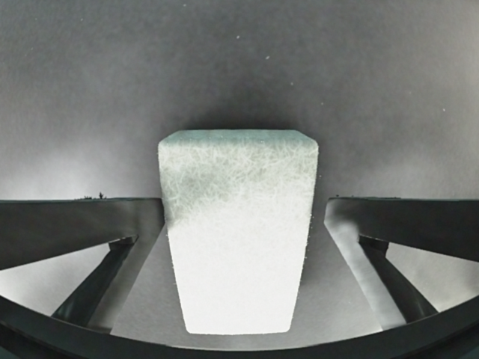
point <420, 52> left-right relation to gripper = Right.
point <84, 140> left-right relation to gripper = Left.
fingertips → point <230, 20> = 82 mm.
depth to point <84, 140> = 109 mm.
